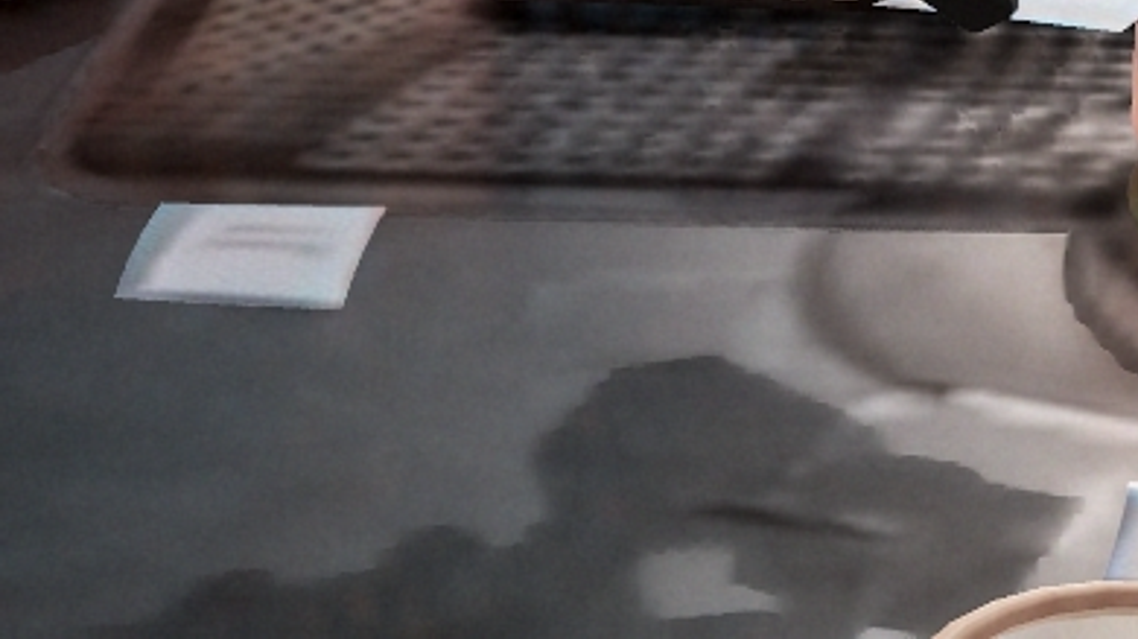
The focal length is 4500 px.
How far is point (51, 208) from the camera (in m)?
0.97
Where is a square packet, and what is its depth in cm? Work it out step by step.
Pixel: (304, 275)
Endpoints: (131, 252), (358, 258)
Span in the image = sqrt((358 - 131)^2 + (258 - 252)^2) = 227 px
Real span ≈ 4.9 cm
Distance from the camera = focal length * real span / span in the image = 4500 * 4.9 / 227 = 97.1 cm
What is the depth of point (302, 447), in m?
0.87
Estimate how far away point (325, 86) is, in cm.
103.9
